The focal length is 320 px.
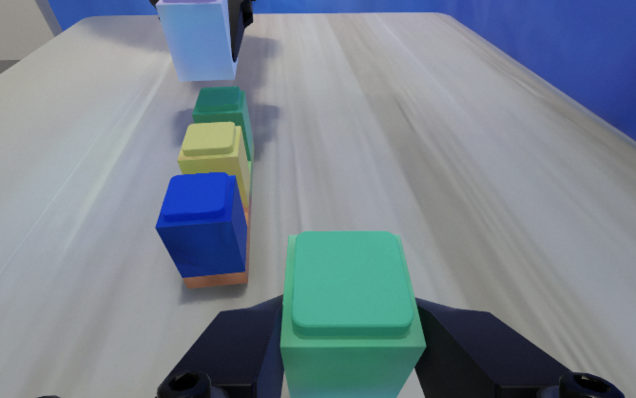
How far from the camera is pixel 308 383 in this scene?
0.083 m

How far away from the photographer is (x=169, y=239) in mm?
139

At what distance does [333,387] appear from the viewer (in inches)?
3.34

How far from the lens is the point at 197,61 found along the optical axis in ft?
0.589

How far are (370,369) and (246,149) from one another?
0.586 ft

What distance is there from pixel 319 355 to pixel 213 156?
0.129 meters

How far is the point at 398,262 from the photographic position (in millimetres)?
77

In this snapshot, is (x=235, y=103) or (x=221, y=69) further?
(x=235, y=103)

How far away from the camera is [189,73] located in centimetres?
18.4

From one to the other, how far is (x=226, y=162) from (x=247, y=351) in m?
0.137

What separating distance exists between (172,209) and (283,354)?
0.090m

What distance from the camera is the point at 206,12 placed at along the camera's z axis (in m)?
0.164

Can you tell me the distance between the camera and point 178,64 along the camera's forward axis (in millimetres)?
179

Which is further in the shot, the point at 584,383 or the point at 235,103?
the point at 235,103

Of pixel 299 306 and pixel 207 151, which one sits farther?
pixel 207 151

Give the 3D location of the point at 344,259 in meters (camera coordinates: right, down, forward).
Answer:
(0.007, 0.015, 0.078)

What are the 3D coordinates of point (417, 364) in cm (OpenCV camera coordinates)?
(2.4, 3.9, 7.4)
